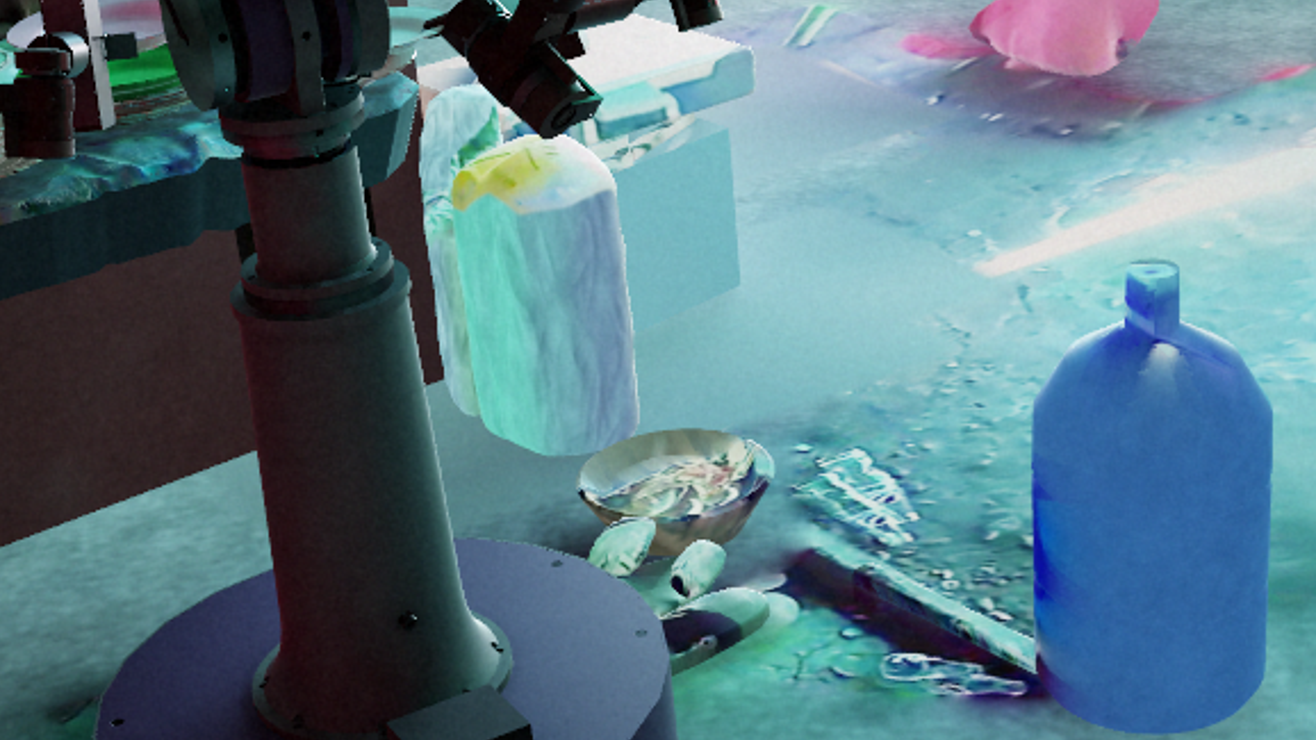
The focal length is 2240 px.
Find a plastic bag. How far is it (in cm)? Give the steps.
Location: (506, 217)
Opposite edges: (527, 134), (562, 455)
Span in the image = sqrt((562 - 527)^2 + (455 - 134)^2) = 323 px
Real span: about 46.2 cm
Depth = focal length * real span / span in the image = 2240 * 46.2 / 323 = 320.4 cm
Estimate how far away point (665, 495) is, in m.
3.008
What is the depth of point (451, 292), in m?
3.303
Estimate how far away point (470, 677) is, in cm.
213.2
